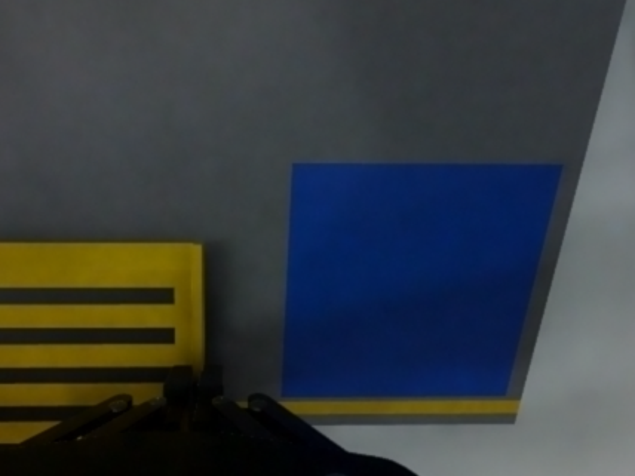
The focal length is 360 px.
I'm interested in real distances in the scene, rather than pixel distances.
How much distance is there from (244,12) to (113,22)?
0.129 ft

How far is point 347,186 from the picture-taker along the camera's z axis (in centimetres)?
13.0

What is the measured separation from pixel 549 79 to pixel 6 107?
17.3 cm

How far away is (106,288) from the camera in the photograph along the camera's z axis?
0.107 meters

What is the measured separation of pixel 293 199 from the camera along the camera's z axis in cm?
12.6

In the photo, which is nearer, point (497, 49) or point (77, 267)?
point (77, 267)

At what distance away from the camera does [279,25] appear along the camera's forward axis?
0.371 ft

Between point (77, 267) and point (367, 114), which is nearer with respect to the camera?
point (77, 267)

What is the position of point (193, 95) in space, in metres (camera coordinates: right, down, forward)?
(-0.041, -0.045, 0.110)

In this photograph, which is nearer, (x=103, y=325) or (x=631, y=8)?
(x=103, y=325)

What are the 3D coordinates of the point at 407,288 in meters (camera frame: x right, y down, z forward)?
(0.030, 0.019, 0.145)

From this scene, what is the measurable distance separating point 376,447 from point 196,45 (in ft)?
0.726

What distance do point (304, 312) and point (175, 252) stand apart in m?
0.053

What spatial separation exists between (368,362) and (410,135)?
0.279 ft

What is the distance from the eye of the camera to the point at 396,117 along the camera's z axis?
0.423ft

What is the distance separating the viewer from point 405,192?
136mm

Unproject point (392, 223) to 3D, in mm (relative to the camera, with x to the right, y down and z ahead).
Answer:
(23, -5, 137)

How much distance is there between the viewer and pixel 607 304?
22.6cm

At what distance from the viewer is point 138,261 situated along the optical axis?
0.110m

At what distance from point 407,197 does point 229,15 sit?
0.082 meters

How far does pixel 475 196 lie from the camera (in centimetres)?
14.2
